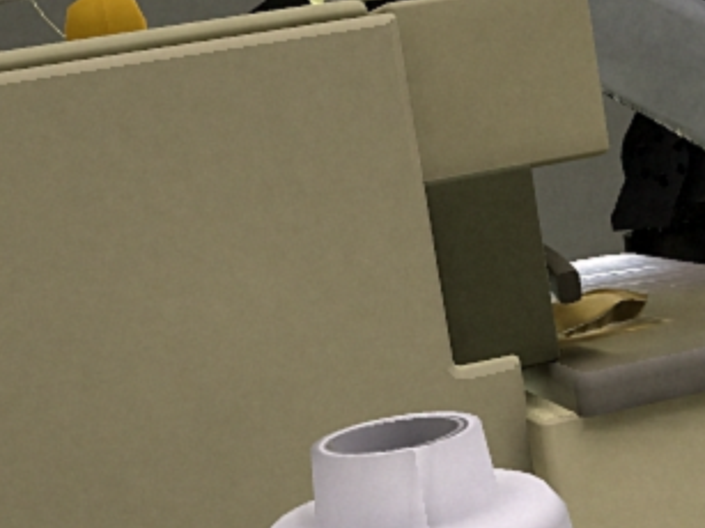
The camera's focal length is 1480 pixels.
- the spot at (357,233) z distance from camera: 372mm
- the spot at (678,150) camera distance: 857mm
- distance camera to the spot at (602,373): 373mm
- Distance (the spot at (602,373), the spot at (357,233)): 71mm
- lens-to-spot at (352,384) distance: 375mm
